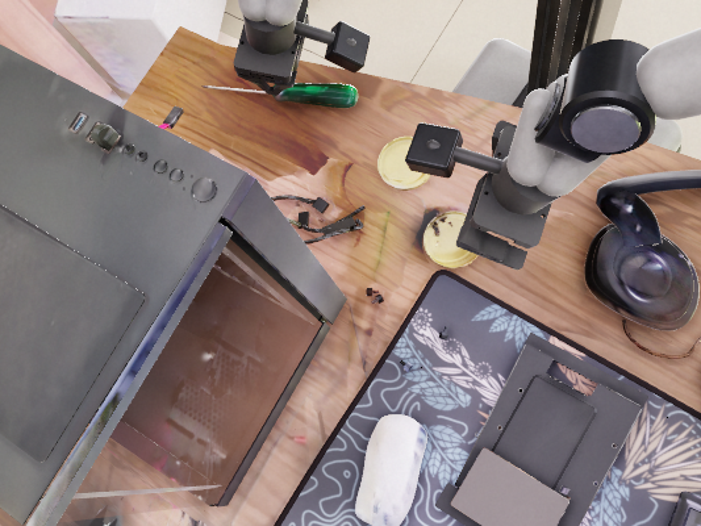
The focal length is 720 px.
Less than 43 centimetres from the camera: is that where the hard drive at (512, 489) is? No
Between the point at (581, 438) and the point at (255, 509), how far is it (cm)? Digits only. 36.5
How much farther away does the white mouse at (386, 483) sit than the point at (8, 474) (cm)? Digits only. 28.2
